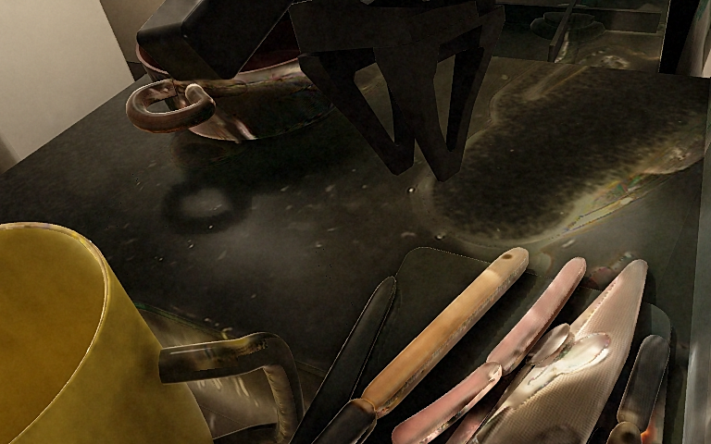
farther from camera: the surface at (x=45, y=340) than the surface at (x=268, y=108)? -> no
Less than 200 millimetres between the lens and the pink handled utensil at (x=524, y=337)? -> no
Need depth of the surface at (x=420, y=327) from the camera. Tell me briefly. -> Approximately 321 millimetres.
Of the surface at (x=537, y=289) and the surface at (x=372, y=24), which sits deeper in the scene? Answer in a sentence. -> The surface at (x=537, y=289) sits farther back.
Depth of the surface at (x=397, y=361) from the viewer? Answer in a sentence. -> I'd say 288 millimetres.
